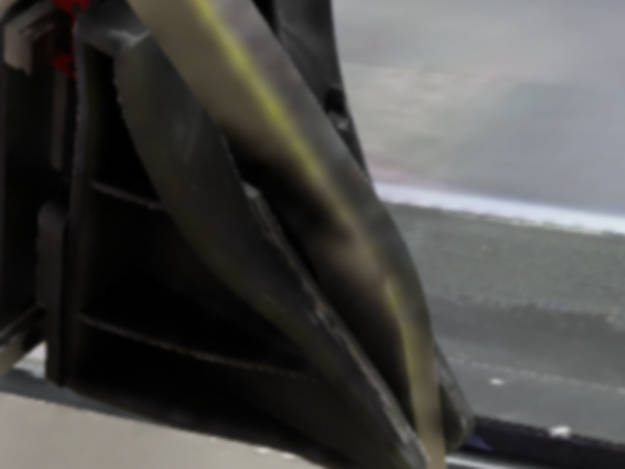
Give me the range from the camera to the surface at 557,88. Answer in metres. Reply in plain English.

About 0.794 m from the camera.

The surface at 206,450 from the surface at 180,106, distance in metres? Reply in plain English.

Close to 0.238 m.

Depth of the surface at 478,180 from the viewer in metres? Reply in plain English.

About 0.733 m.

What's the as-the-crow-flies distance from the surface at 266,264 to the surface at 474,120 in metres? Reply in plain English.

I get 0.386 m.

What is the true 3D distance from the surface at 557,88 to the surface at 281,69 in metres? Reply in plain English.

They're about 0.451 m apart.

